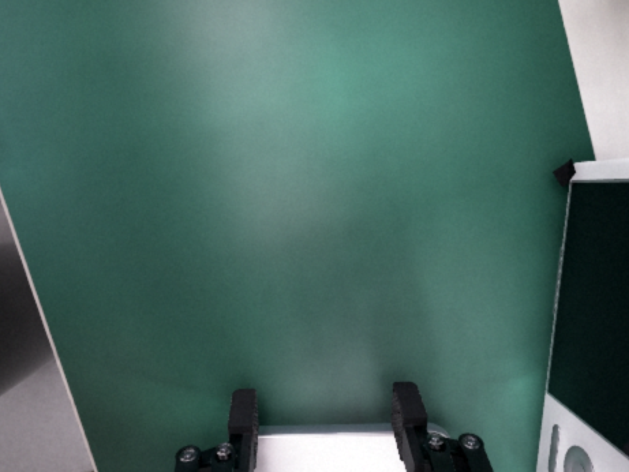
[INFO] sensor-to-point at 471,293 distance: 18.5 centimeters.
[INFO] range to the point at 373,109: 17.9 centimeters.
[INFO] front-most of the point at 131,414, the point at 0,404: The point at 131,414.
